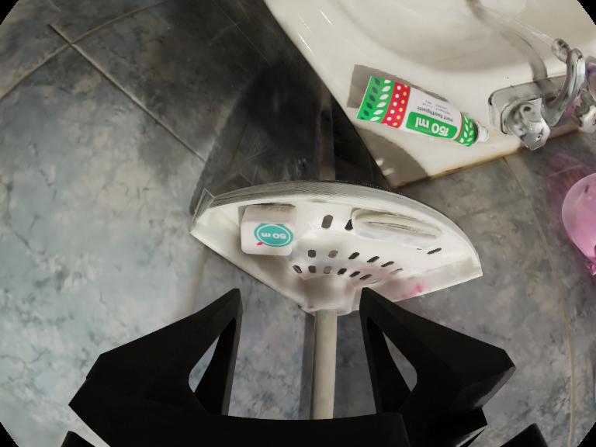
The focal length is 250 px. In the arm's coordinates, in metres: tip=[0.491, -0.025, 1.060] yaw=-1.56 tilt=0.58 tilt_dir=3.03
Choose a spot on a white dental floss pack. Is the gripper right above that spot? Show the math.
White dental floss pack: at (259, 230)
Going straight down, the gripper lands at: (318, 10)
Error right in the picture ~ -0.033 m
Error up in the picture ~ -0.031 m
Picture right, in the arm's axes = (cos(yaw), sin(yaw)) = (cos(-1.56), sin(-1.56)) = (0.011, -1.000)
Picture up, in the arm's axes = (-sin(yaw), cos(yaw)) = (1.000, 0.011)
Move = error right * picture right + error up * picture up = -0.033 * (0.011, -1.000) + (-0.031) * (1.000, 0.011) = (-0.031, 0.033) m
Target = tip + move = (0.491, -0.025) + (-0.031, 0.033) = (0.460, 0.008) m
Distance to move = sqrt((-0.031)**2 + 0.033**2) = 0.045 m
Lined up (within 0.02 m)? 0.045 >= 0.02, so no
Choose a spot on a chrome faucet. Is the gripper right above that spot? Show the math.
Chrome faucet: at (538, 94)
Going straight down, the gripper lands at: (318, 10)
Error right in the picture ~ 0.256 m
Error up in the picture ~ 0.069 m (measured parallel to the ground, though from here the point appears below the landing spot)
Picture right, in the arm's axes = (cos(yaw), sin(yaw)) = (cos(-1.56), sin(-1.56)) = (0.011, -1.000)
Picture up, in the arm's axes = (-sin(yaw), cos(yaw)) = (1.000, 0.011)
Move = error right * picture right + error up * picture up = 0.256 * (0.011, -1.000) + 0.069 * (1.000, 0.011) = (0.072, -0.255) m
Target = tip + move = (0.491, -0.025) + (0.072, -0.255) = (0.563, -0.280) m
Distance to move = sqrt(0.072**2 + (-0.255)**2) = 0.265 m
Lined up (within 0.02 m)? 0.265 >= 0.02, so no
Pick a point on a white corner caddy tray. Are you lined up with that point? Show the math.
White corner caddy tray: at (458, 268)
Going straight down, the gripper lands at: (318, 10)
Error right in the picture ~ 0.163 m
Error up in the picture ~ -0.094 m
Picture right, in the arm's axes = (cos(yaw), sin(yaw)) = (cos(-1.56), sin(-1.56)) = (0.011, -1.000)
Picture up, in the arm's axes = (-sin(yaw), cos(yaw)) = (1.000, 0.011)
Move = error right * picture right + error up * picture up = 0.163 * (0.011, -1.000) + (-0.094) * (1.000, 0.011) = (-0.092, -0.164) m
Target = tip + move = (0.491, -0.025) + (-0.092, -0.164) = (0.399, -0.189) m
Distance to move = sqrt((-0.092)**2 + (-0.164)**2) = 0.188 m
Lined up (within 0.02 m)? 0.188 >= 0.02, so no
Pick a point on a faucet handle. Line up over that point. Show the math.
Faucet handle: at (531, 128)
Going straight down, the gripper lands at: (318, 10)
Error right in the picture ~ 0.224 m
Error up in the picture ~ 0.040 m (measured parallel to the ground, though from here the point appears below the landing spot)
Picture right, in the arm's axes = (cos(yaw), sin(yaw)) = (cos(-1.56), sin(-1.56)) = (0.011, -1.000)
Picture up, in the arm's axes = (-sin(yaw), cos(yaw)) = (1.000, 0.011)
Move = error right * picture right + error up * picture up = 0.224 * (0.011, -1.000) + 0.040 * (1.000, 0.011) = (0.042, -0.224) m
Target = tip + move = (0.491, -0.025) + (0.042, -0.224) = (0.533, -0.249) m
Distance to move = sqrt(0.042**2 + (-0.224)**2) = 0.228 m
Already lined up (within 0.02 m)? 0.228 >= 0.02, so no
